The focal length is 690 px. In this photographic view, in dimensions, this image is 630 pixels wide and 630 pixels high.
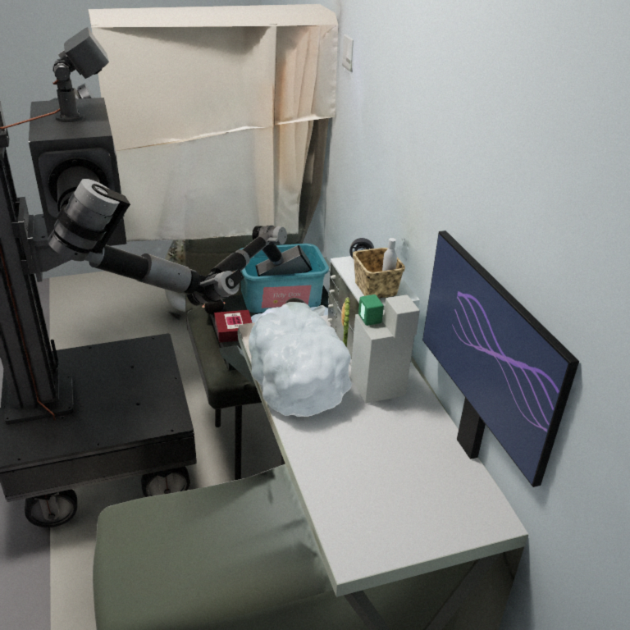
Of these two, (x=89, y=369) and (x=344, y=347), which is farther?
(x=89, y=369)

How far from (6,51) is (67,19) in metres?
0.281

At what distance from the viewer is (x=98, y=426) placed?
6.570 feet

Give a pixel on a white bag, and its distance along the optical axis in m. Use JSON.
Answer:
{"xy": [312, 376], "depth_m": 1.436}

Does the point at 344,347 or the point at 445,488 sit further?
the point at 344,347

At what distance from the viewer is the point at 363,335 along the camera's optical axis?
1499 mm

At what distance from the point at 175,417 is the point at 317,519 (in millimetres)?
875

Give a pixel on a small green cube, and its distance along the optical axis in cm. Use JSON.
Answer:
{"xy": [369, 305], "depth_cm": 147.6}

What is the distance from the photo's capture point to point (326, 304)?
2.256m

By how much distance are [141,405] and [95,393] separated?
16.0 cm

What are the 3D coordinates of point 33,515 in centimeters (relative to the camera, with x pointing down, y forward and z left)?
(61.1, 210.0, 85.8)

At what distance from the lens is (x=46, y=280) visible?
132.79 inches

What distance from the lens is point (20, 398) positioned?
203.0cm

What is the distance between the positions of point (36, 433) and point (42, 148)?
84.9cm

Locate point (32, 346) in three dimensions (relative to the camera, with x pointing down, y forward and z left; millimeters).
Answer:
(87, 1900, 779)

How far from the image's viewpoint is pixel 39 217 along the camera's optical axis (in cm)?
183.9

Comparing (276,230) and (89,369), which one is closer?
(276,230)

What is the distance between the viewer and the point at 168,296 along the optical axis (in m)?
3.026

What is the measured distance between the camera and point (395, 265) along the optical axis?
1.563 metres
